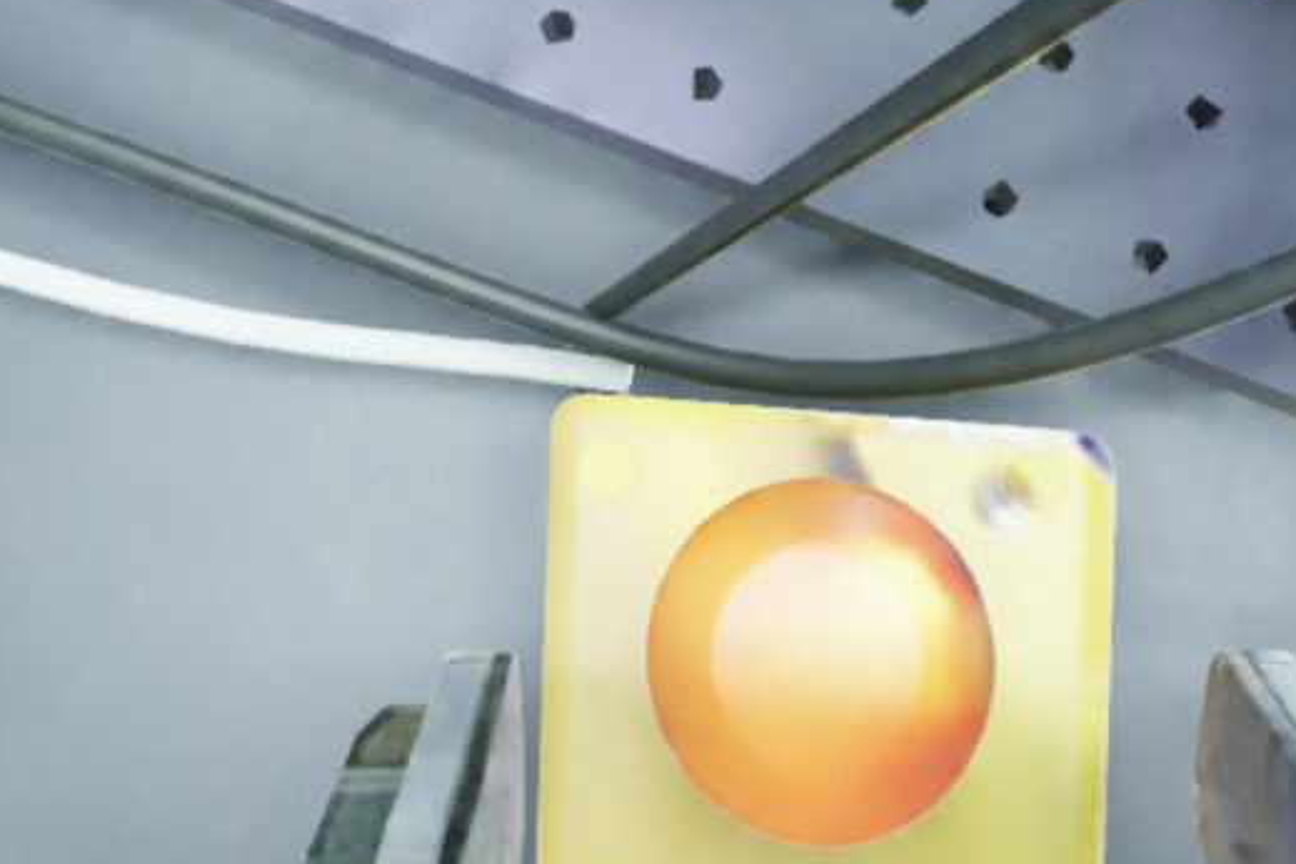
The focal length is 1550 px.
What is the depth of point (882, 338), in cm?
25.6
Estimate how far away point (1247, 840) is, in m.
0.139
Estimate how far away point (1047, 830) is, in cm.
19.7
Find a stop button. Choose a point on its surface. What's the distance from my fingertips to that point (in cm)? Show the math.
Where the fingertips would meet: pixel (855, 699), depth ≈ 15.9 cm
Stop button: pixel (940, 638), depth ≈ 16.2 cm
Ahead = object depth − fingertip depth = 16.2 − 15.9 = 0.3 cm
Right of the fingertips ≈ 0.9 cm
Down from the fingertips ≈ -0.6 cm
Distance = √(ahead² + right² + down²) = √(0.3² + 0.9² + (-0.6)²) = 1.1 cm
